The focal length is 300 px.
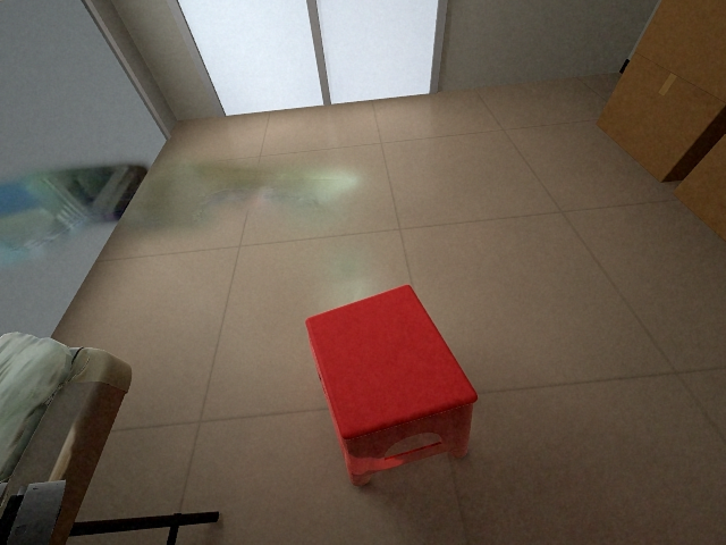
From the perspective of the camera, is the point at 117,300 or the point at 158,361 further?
the point at 117,300

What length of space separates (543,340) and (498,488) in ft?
1.717

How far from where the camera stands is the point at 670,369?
1.022 metres

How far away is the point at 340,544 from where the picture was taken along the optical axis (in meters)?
0.813

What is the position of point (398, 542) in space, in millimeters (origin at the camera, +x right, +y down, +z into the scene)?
(95, 713, 807)

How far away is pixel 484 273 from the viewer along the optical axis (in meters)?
1.313

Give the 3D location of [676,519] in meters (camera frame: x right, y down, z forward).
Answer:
(0.819, 0.644, 0.796)

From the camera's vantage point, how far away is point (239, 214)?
1.663 meters

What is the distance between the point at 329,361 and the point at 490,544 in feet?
2.197

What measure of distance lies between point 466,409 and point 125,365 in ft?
1.929

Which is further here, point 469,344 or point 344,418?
point 469,344

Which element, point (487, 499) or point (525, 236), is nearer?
point (487, 499)

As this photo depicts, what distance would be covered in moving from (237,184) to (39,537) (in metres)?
1.865

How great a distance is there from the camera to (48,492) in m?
0.207

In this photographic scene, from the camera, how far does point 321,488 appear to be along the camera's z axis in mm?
889

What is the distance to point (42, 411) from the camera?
350 mm

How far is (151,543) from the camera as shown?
2.760 feet
